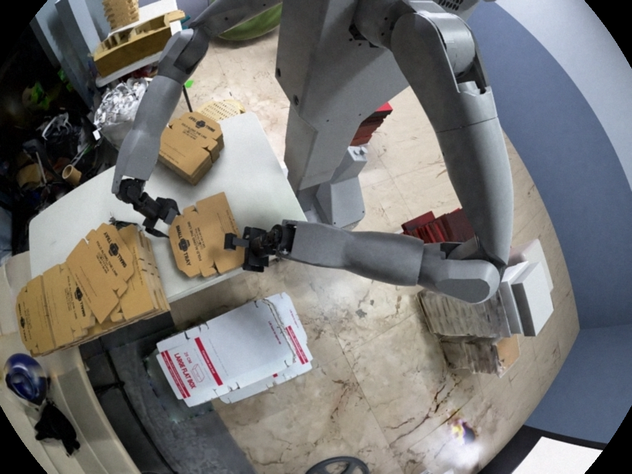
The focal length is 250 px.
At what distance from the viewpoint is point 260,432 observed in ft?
3.920

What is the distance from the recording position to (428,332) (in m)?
1.574

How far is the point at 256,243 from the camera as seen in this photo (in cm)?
63.6

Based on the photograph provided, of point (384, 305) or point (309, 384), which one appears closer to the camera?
point (309, 384)

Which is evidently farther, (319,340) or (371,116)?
(371,116)

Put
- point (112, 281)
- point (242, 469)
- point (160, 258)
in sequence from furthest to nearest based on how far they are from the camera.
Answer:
1. point (242, 469)
2. point (160, 258)
3. point (112, 281)

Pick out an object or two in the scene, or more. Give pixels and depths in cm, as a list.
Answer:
- brown cardboard blank [99,278]: 50.8 cm

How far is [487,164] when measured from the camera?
11.35 inches

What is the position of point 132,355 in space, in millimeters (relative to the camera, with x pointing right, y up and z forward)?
(-1197, -775, 1163)

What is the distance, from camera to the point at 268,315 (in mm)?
1116

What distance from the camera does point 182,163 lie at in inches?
28.23

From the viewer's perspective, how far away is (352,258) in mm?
482

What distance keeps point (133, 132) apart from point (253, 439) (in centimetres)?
171.4

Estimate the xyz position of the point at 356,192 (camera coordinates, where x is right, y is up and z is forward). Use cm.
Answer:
(21.3, 23.3, 127.7)

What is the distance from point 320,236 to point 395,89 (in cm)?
45.3

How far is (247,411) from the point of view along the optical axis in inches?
48.21

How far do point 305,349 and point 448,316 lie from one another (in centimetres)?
91.1

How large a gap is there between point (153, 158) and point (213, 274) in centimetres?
37.6
